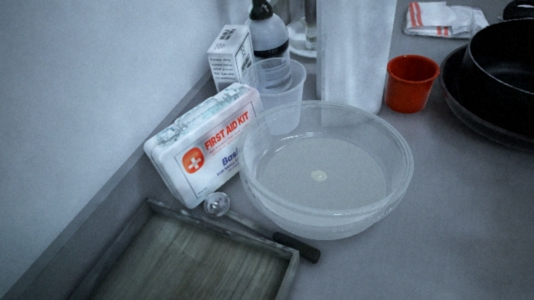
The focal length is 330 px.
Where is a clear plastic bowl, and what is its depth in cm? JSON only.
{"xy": [300, 177], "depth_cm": 53.1}
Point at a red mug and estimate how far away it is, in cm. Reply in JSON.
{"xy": [407, 82], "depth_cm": 58.7}
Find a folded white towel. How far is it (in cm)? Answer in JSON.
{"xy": [448, 16], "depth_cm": 82.6}
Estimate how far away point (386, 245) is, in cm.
46.3
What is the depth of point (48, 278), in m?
0.40
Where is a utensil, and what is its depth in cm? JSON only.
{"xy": [308, 252], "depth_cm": 45.4}
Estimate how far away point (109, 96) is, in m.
0.45
